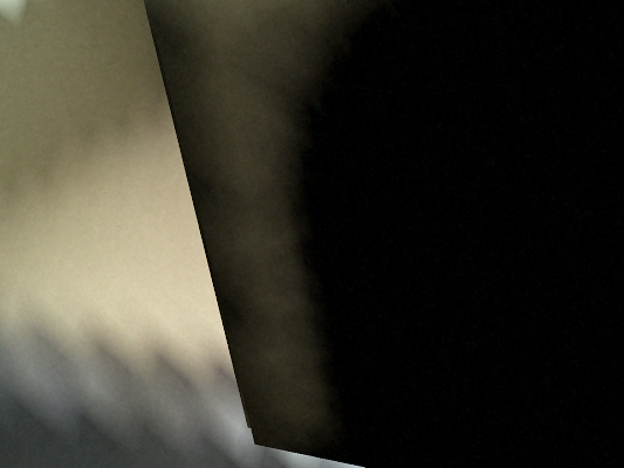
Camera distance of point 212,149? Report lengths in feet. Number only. 12.4
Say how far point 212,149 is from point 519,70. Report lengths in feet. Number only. 4.5
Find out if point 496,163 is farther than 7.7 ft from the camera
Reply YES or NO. YES.
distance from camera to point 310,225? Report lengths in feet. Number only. 12.4
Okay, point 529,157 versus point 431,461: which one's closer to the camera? point 529,157
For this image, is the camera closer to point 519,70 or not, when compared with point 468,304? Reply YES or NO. YES.
